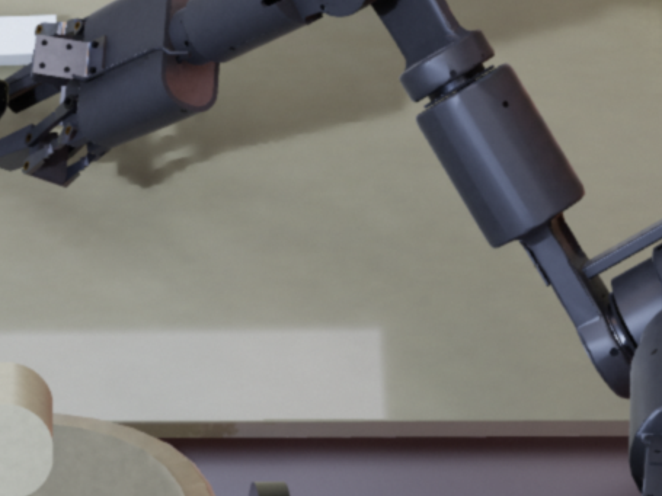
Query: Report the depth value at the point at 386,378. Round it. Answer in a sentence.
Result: I'd say 1.9 metres.
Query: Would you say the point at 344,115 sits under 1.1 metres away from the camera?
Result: No.
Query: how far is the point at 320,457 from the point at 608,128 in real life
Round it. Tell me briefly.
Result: About 0.8 metres.
